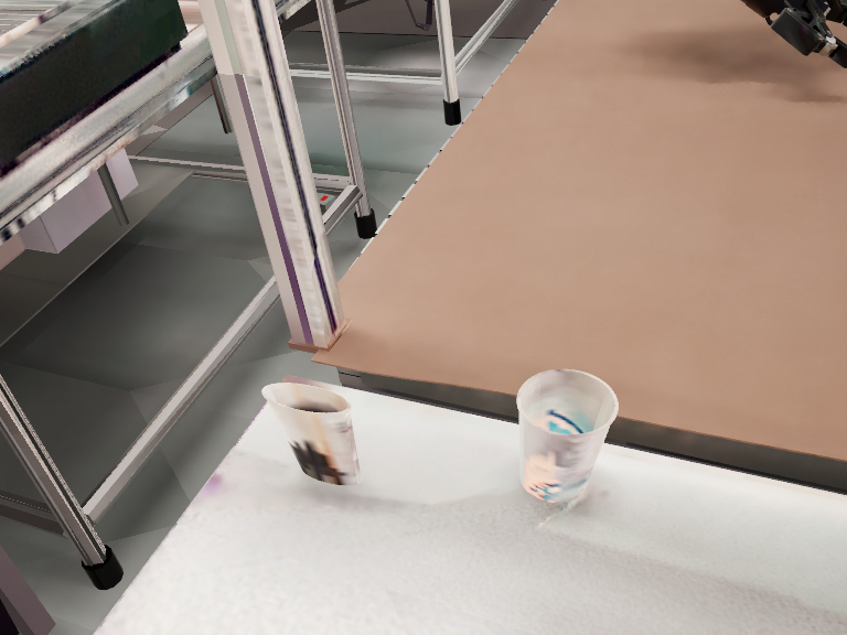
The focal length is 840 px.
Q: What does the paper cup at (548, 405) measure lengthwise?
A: Best guess, 0.105 m.
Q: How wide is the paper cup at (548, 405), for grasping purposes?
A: I'd say 0.064 m.
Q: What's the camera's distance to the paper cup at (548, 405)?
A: It's roughly 0.661 m from the lens.
